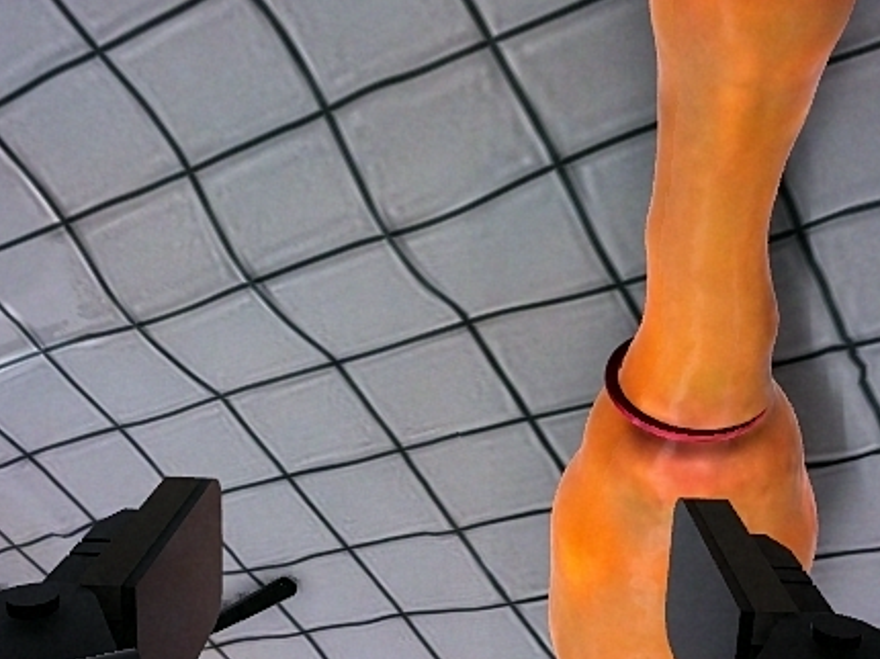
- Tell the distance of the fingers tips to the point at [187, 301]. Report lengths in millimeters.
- 181 mm
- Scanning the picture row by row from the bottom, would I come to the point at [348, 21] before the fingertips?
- no
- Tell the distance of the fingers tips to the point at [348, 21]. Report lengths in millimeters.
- 144 mm
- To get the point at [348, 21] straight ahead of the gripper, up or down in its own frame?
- up
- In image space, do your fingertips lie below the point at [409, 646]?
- no
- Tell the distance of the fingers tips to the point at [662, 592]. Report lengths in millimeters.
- 125 mm
